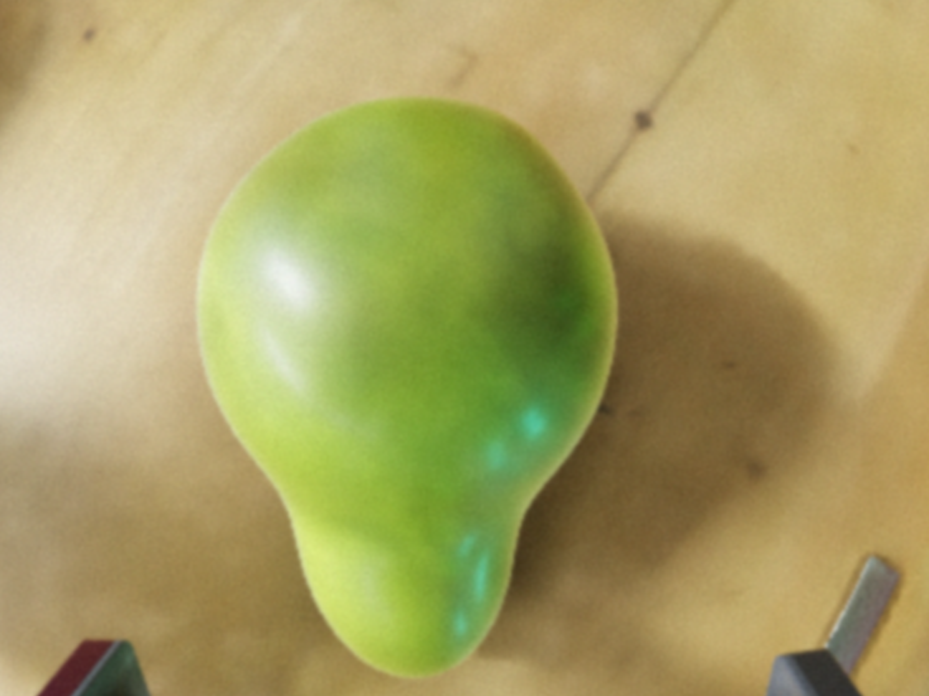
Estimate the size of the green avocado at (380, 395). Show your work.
Real span ≈ 5.4 cm
Opposite edges: (253, 459), (614, 278)
Apparent span = √((614 - 253)² + (459 - 278)²) = 404 px
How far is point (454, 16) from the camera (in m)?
0.129
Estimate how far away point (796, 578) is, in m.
0.133
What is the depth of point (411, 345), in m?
0.071
